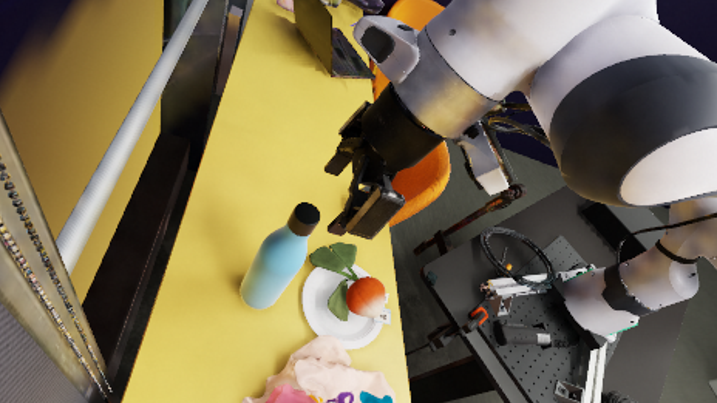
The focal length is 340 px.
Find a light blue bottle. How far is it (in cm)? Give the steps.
Pixel: (275, 255)
Edges: (254, 258), (293, 277)
Size in pixels = √((293 − 254)² + (277 − 258)²) = 43 px
Real size ≈ 6.5 cm
Distance from the camera = focal length × real size ÷ size in pixels = 340 × 6.5 ÷ 43 = 51.4 cm
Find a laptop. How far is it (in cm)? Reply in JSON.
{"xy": [320, 31], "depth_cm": 105.8}
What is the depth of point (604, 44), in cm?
22.4
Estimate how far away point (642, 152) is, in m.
0.190
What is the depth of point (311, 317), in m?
0.616
